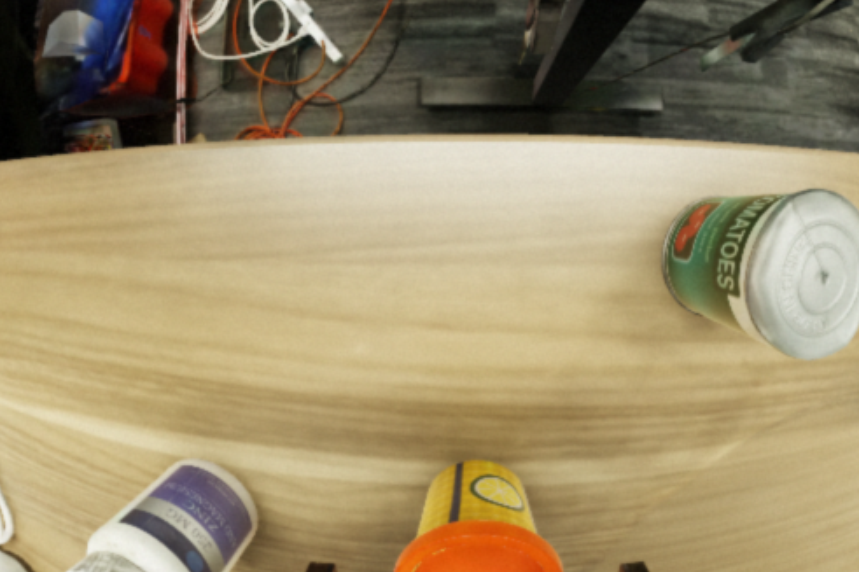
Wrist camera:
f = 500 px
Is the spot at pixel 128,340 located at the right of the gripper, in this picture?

No

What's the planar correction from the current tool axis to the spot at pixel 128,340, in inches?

It's 5.7 in to the left and 2.1 in up.

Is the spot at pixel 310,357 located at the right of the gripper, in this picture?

No

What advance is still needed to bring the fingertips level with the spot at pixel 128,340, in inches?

Looks like 1.8 in.

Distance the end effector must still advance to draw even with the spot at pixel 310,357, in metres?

Approx. 0.045 m.

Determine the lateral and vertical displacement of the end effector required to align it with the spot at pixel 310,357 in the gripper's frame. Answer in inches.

In the gripper's frame, pointing the fingers straight at the spot at pixel 310,357 calls for a shift of 2.4 in to the left and 2.1 in up.

